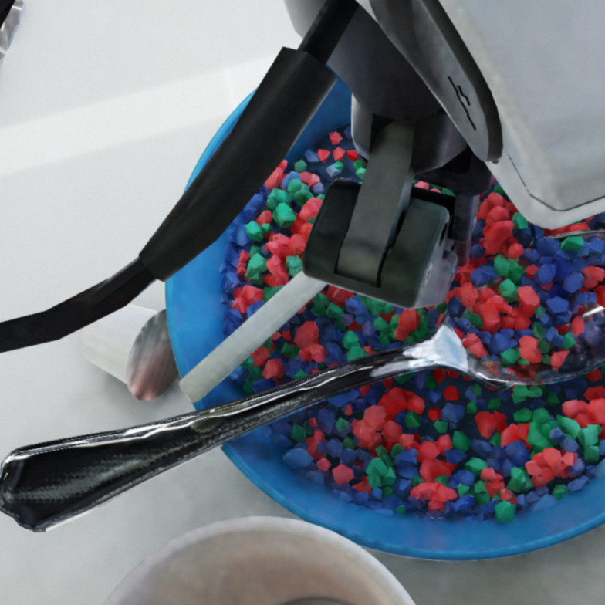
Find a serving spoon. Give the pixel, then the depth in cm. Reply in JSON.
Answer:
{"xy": [23, 487], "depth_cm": 29.1}

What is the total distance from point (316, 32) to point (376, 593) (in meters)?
0.155

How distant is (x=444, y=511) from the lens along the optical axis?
1.034 feet

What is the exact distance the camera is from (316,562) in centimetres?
27.7

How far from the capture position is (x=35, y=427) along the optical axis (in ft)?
1.266

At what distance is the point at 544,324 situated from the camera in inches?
12.69

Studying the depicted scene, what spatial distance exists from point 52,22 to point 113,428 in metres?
0.179

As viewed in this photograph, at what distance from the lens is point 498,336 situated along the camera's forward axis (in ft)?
1.068

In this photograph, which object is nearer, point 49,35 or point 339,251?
point 339,251

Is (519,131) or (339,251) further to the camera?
(339,251)

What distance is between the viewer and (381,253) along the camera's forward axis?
0.726 feet

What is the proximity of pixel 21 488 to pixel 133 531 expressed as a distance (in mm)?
85

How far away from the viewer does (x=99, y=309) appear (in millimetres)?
158

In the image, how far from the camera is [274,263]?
342 millimetres

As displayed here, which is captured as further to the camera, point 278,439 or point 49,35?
point 49,35

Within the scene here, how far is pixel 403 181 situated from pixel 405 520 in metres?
0.129

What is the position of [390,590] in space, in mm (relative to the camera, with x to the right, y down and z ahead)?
(20, 66, 240)

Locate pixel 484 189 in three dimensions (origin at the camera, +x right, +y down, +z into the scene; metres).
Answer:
(0.045, -0.028, 0.257)
